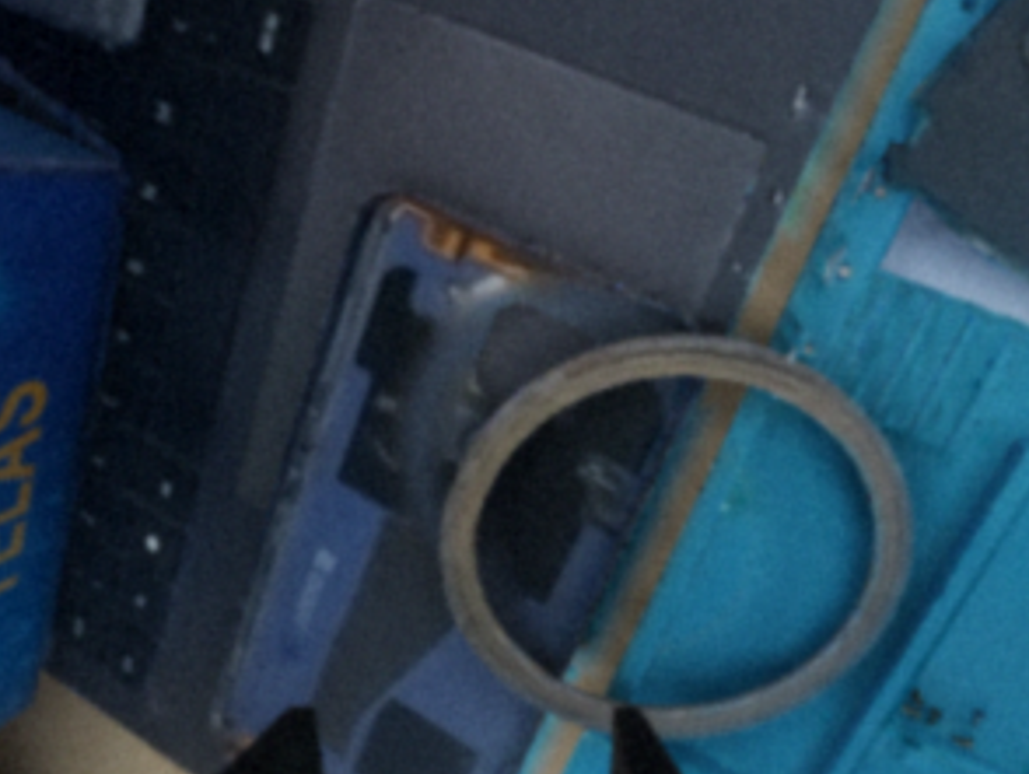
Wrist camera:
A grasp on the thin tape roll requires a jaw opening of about 3.5 inches.
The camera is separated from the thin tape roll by 5.9 inches.
